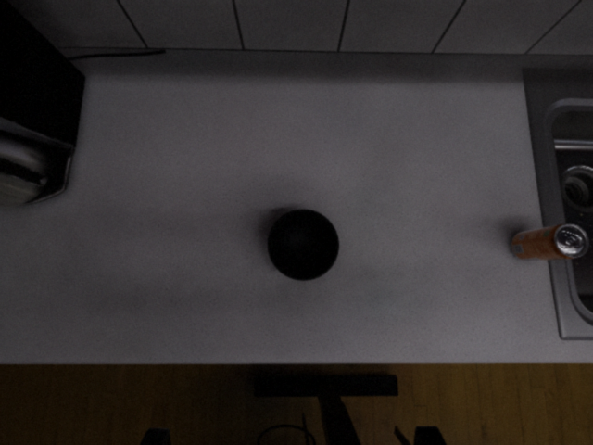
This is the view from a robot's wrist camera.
distance from camera to the orange can at (527,242) (metres): 0.546
which nearer the spot at (64,313) or the spot at (306,369): spot at (64,313)
camera range to the spot at (411,109) (metres): 0.640
